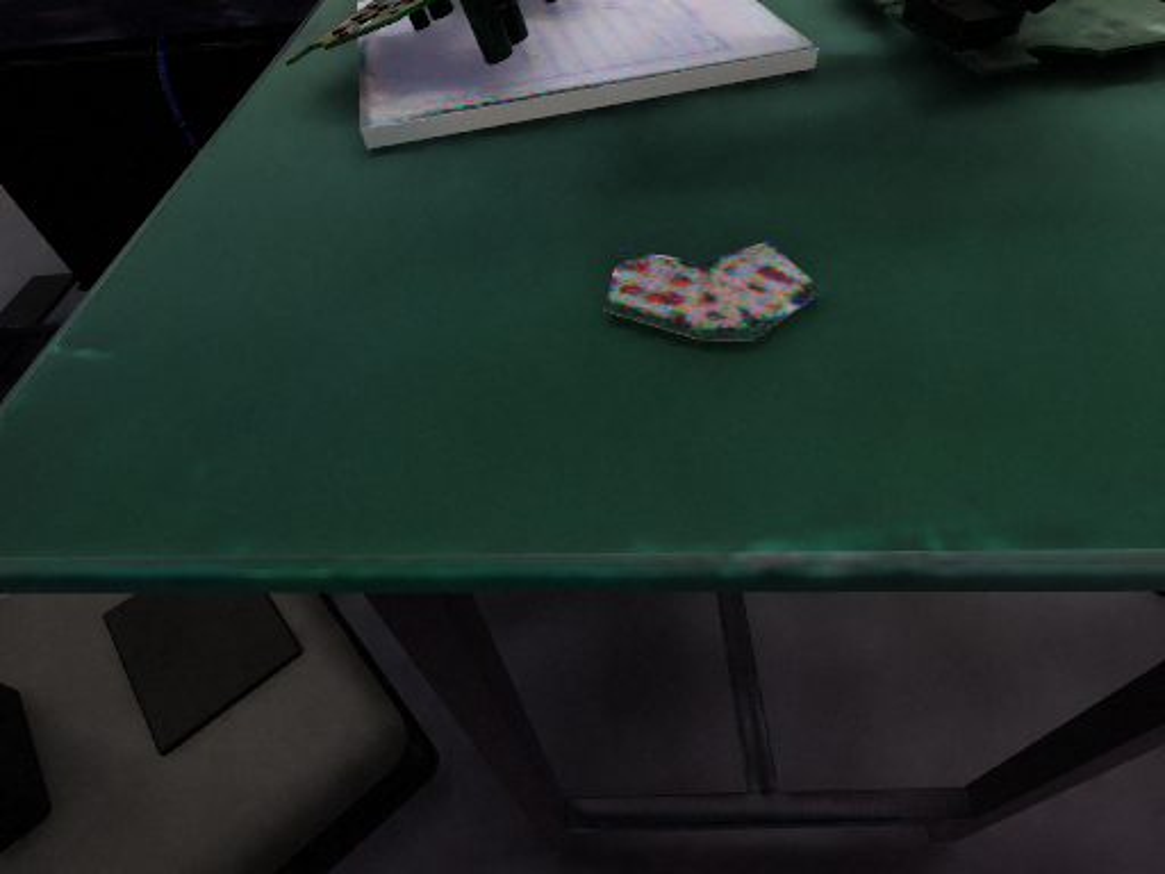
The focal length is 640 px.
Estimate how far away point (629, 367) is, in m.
0.13
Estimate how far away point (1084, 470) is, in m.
0.10
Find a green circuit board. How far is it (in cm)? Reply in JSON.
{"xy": [372, 21], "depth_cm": 20.3}
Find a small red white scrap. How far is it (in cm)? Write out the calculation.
Position in the image: (738, 283)
Edge pixels: (605, 300), (820, 287)
Span in the image = sqrt((820 - 605)**2 + (300 - 287)**2) = 215 px
Real span ~ 4.5 cm
Distance = focal length * real span / span in the image = 640 * 4.5 / 215 = 13.4 cm
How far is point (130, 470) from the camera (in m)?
0.12
